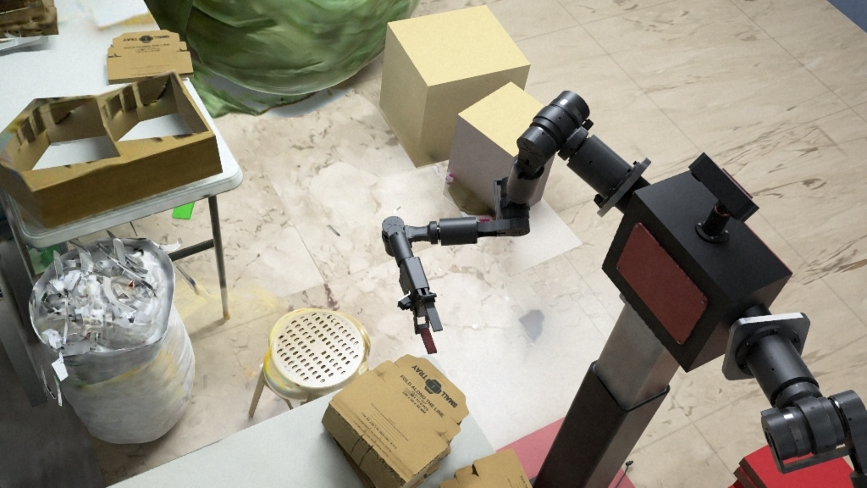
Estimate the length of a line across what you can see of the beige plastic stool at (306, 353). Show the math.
Actual size ≈ 35.3 cm
Opposite edges: (260, 373), (365, 329)
Apparent size = √((365 − 260)² + (373 − 329)²) = 114 px
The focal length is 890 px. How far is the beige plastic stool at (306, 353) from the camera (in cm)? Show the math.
Distance from the camera = focal length × actual size / apparent size = 890 × 35.3 / 114 = 275.6 cm
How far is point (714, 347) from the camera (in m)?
1.878
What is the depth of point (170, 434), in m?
2.843
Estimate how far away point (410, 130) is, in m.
3.665
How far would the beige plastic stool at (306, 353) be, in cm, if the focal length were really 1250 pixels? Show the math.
Distance from the camera = focal length × actual size / apparent size = 1250 × 35.3 / 114 = 387.1 cm
